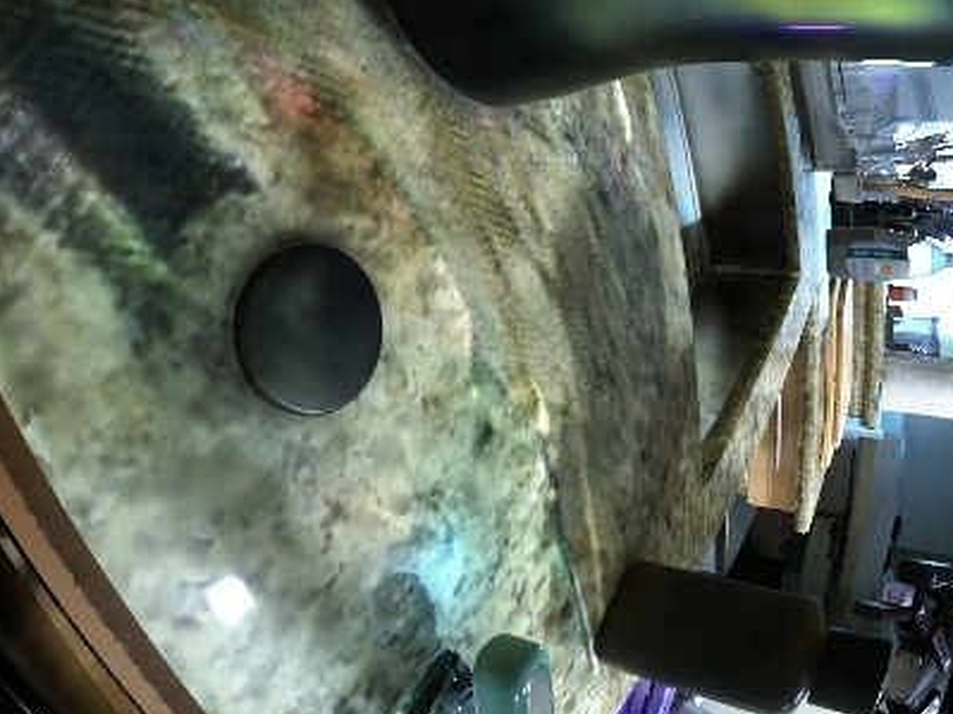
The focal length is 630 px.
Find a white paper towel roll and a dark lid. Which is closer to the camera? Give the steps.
White paper towel roll: pixel (918, 392), depth ~ 121.7 cm
Dark lid: pixel (311, 352), depth ~ 17.1 cm
Comparison: 17.1 < 121.7
Answer: dark lid
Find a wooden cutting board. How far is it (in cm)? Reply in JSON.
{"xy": [841, 342], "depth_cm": 105.8}
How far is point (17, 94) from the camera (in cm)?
11.0
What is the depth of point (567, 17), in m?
0.15
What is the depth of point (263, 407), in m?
0.17
